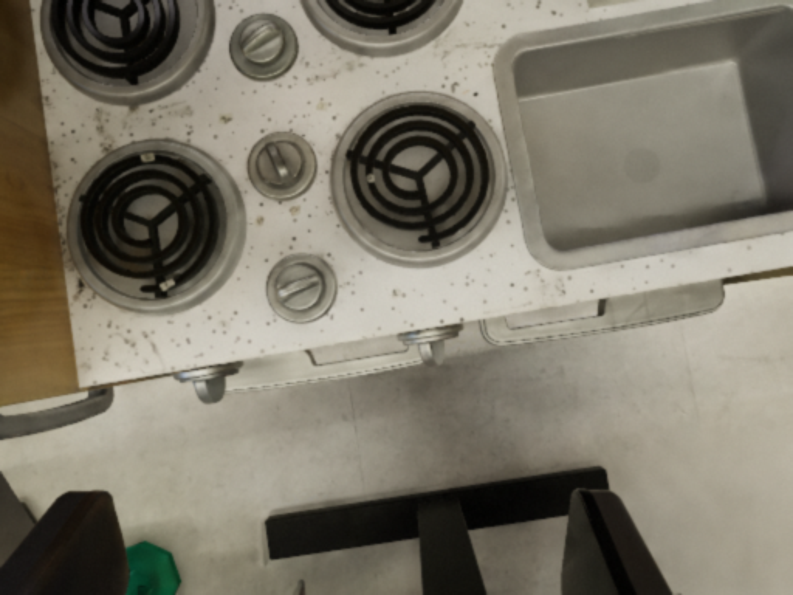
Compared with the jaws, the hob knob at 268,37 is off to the left.
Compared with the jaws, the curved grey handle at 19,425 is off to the left.
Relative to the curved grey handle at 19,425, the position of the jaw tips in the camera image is lower.
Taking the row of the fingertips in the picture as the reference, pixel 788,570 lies below it.
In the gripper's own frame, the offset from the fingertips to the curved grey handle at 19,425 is 27.0 cm left, 16.6 cm down and 25.6 cm forward.
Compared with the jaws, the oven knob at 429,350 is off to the right.
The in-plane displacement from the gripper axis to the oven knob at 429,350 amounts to 3.6 cm right and 13.4 cm down.
